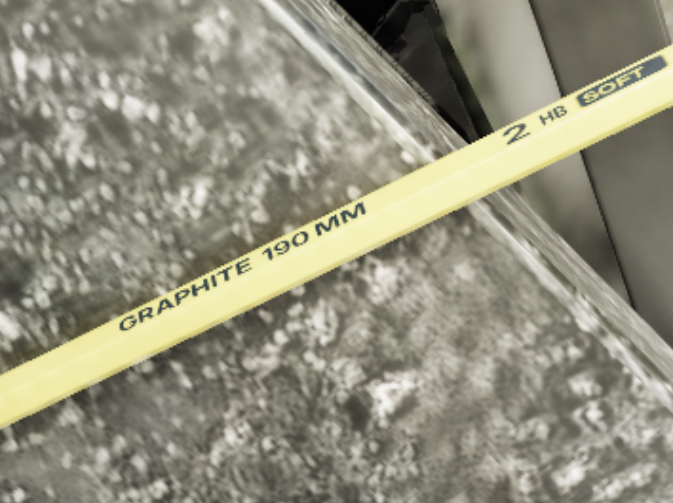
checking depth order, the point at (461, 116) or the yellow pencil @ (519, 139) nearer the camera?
The yellow pencil @ (519, 139).
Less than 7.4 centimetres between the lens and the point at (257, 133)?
No.
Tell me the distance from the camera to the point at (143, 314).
17.6 centimetres.
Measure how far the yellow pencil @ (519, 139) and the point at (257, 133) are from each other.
3.6 centimetres.
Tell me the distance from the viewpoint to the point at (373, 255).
17.8 centimetres.
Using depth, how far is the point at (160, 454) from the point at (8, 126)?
5.6 centimetres.
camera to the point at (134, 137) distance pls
17.1 centimetres.
